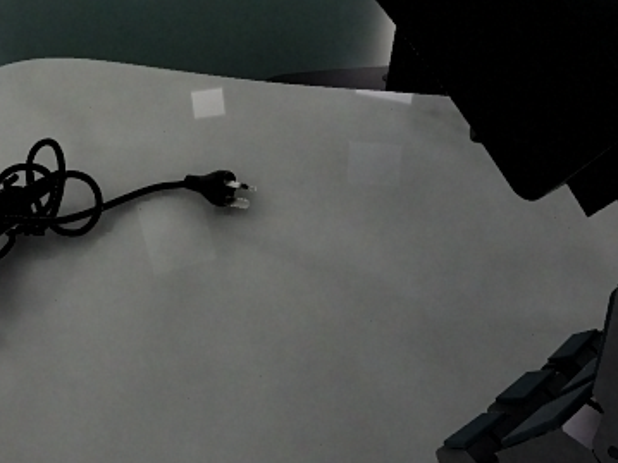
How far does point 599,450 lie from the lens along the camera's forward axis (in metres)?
0.096

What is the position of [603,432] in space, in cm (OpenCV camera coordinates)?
(6.8, 4.6, 9.4)

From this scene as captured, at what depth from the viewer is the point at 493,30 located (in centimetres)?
7.9

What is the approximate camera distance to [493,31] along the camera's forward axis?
0.080 meters

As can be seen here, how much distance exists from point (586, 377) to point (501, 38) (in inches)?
4.50

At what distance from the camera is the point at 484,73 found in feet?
0.280

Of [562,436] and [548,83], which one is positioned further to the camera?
[562,436]

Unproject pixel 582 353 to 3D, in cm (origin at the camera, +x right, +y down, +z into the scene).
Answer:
(11.4, 5.0, 18.1)

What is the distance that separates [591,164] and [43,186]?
34.9 cm

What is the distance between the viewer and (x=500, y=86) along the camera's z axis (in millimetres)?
84

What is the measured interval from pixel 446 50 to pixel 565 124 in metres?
0.029

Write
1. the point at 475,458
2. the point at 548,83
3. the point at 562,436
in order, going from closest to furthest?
the point at 548,83, the point at 562,436, the point at 475,458

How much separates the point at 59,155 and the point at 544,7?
333 mm

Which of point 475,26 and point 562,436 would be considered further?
point 562,436

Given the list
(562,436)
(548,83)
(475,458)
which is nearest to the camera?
(548,83)

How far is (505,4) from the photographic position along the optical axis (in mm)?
75

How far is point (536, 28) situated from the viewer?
0.072 meters

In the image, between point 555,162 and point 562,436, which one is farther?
point 562,436

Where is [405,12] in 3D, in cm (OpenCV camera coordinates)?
(2.0, -4.6, 9.7)

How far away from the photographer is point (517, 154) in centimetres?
8.6

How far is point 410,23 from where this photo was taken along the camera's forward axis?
0.317 ft
